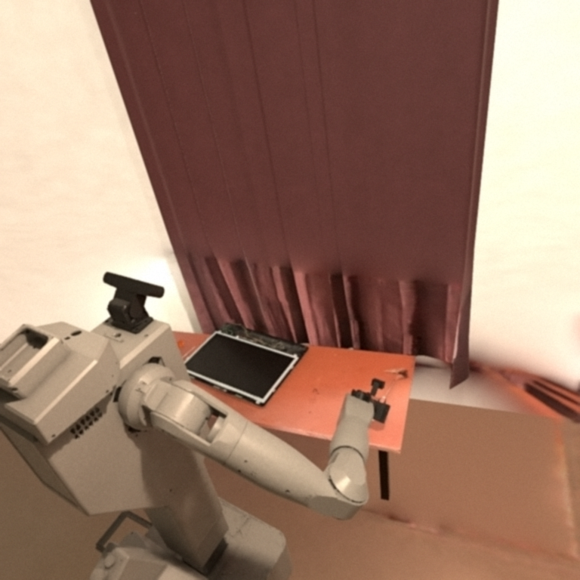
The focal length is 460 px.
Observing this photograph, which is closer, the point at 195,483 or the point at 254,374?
the point at 195,483

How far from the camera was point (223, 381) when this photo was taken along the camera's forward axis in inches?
74.67

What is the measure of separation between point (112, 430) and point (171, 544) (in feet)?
2.332

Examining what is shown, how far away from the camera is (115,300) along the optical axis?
3.620 feet

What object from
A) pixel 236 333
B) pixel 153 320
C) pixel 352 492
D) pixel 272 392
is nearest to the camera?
pixel 352 492

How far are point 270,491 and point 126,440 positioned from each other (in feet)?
1.191

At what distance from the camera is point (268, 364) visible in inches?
76.49

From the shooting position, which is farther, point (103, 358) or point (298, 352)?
point (298, 352)

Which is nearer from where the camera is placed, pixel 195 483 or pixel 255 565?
pixel 195 483

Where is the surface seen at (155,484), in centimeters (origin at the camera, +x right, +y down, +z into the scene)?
(-35.4, 51.1, 119.9)

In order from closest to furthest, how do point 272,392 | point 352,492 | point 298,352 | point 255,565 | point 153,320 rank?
point 352,492 < point 153,320 < point 255,565 < point 272,392 < point 298,352

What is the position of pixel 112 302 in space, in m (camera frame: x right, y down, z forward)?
(-0.430, 0.030, 1.102)

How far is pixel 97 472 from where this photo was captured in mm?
1024

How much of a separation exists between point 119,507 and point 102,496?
0.255ft

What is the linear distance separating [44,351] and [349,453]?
739 millimetres

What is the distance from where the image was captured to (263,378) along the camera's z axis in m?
1.877

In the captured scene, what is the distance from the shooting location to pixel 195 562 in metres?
1.467

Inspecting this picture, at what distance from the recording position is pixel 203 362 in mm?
2010

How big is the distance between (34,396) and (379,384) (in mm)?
1089

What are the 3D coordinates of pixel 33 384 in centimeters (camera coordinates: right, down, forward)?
(-49.7, 18.2, 88.4)

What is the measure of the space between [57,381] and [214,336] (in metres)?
1.263

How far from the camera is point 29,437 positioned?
0.888m

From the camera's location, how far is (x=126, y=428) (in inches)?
42.27
